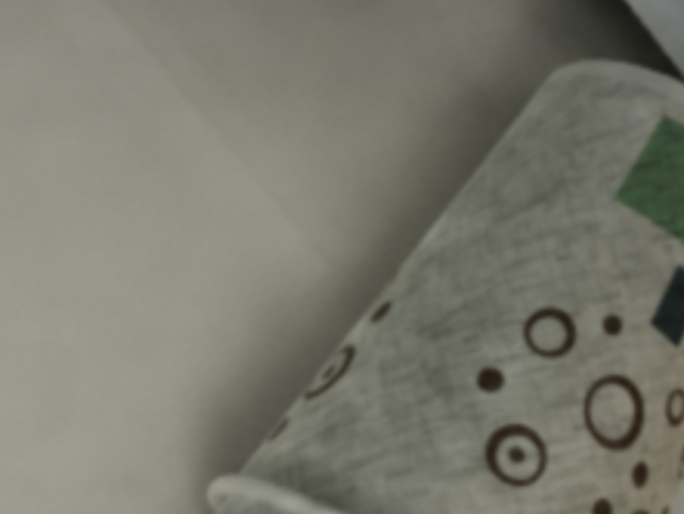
the patterned paper cup at (527, 342)-pixel (236, 66) closer to camera	The patterned paper cup at (527, 342)
pixel (332, 72)-pixel (348, 512) closer to camera	Pixel (348, 512)
range the patterned paper cup at (527, 342) to pixel (360, 32)	0.099 meters
measured depth of pixel (221, 184)	0.347 meters
pixel (224, 134) z distance from camera	0.348 meters
pixel (360, 32) camera range	0.358 meters
pixel (140, 199) to pixel (224, 134) dist	0.023 meters
